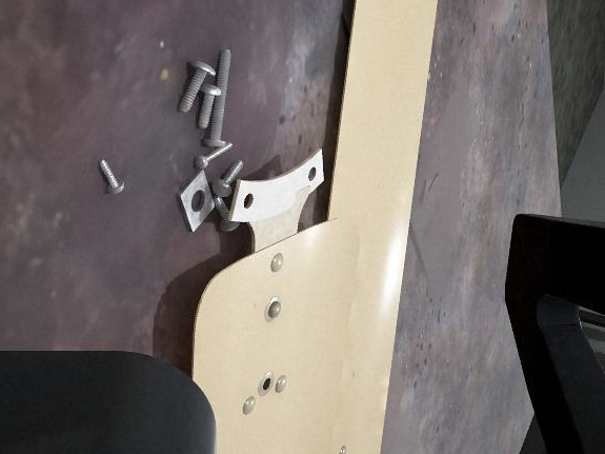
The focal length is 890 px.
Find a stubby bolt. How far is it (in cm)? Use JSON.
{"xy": [208, 102], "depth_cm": 36.6}
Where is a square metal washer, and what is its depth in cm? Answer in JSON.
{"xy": [197, 181], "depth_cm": 37.6}
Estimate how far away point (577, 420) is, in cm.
11.0
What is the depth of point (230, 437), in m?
0.420
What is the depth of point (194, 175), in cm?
37.6
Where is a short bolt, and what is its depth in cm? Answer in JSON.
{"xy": [201, 74], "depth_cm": 35.5}
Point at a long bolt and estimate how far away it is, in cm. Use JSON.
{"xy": [226, 56], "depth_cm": 37.2}
